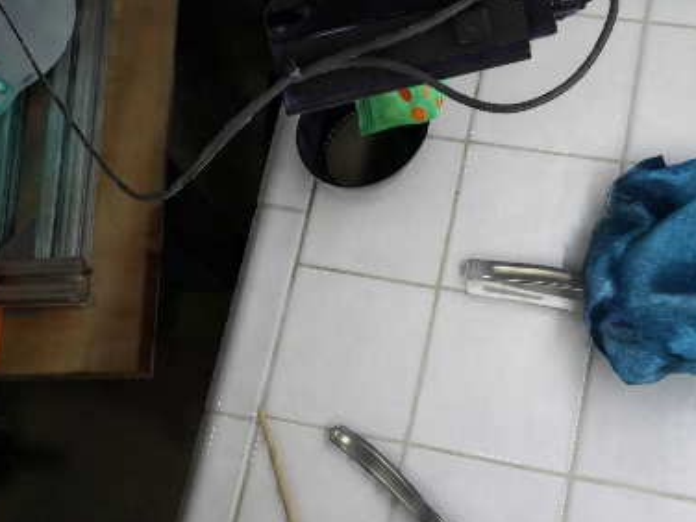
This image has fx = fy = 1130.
the silver fork at 372,467 z distance from camera:
759 millimetres
spatial distance the silver fork at 372,467 to pixel 352,382:
62 millimetres
the wooden skewer at 273,450 range from camera:
779 millimetres
the utensil at 558,302 range from camera:
767 millimetres
Distance (the wooden skewer at 273,450, the utensil at 558,302):
219 millimetres
viewer distance to pixel 595,91:
818 millimetres
range to pixel 589,176:
800 millimetres
